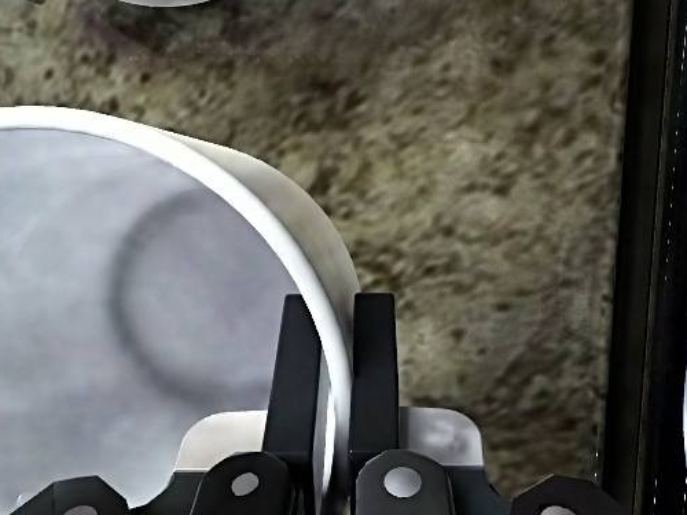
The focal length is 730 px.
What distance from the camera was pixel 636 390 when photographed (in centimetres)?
33.9

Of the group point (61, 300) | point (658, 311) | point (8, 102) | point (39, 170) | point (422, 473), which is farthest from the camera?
point (8, 102)

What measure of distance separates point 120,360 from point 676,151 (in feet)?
0.750

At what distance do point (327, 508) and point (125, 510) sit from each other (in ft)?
0.109

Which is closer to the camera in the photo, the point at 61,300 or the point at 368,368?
the point at 368,368

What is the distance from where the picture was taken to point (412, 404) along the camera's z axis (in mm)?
385

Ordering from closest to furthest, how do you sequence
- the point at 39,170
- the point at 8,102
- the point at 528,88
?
the point at 39,170, the point at 528,88, the point at 8,102

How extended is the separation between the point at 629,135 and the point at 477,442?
0.985ft

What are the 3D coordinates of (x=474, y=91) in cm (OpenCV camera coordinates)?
(6.5, -8.2, 36.0)

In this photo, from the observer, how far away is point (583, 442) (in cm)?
37.9

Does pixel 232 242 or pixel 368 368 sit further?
pixel 232 242

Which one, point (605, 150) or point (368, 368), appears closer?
point (368, 368)

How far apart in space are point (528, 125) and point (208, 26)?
16.6 centimetres

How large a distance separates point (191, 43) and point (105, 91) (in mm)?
51

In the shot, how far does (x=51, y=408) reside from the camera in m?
0.188

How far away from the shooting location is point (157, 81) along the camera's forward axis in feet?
1.228

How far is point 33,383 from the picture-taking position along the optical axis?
0.186 metres

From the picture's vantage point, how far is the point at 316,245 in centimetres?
12.6

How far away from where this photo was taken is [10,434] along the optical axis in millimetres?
171

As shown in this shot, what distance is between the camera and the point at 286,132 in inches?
14.63

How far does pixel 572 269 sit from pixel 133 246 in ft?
0.763

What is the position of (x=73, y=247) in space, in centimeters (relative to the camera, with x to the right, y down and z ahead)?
(-7.1, -0.3, 19.7)

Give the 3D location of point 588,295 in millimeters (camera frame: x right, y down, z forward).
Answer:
(125, 20, 368)
